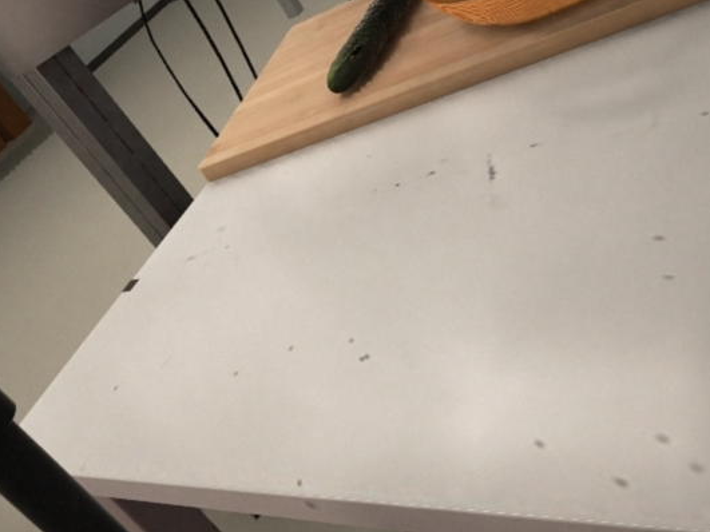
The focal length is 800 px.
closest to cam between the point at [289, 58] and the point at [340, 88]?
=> The point at [340, 88]
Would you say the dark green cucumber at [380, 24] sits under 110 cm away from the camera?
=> Yes
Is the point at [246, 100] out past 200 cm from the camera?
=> No
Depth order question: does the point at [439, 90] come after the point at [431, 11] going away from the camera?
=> No
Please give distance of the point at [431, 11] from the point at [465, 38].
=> Around 12.6 cm
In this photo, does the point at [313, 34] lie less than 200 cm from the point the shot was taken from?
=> Yes
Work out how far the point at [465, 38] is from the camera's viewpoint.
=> Around 75.9 cm
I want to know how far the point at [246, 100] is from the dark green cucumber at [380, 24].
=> Around 20.9 cm
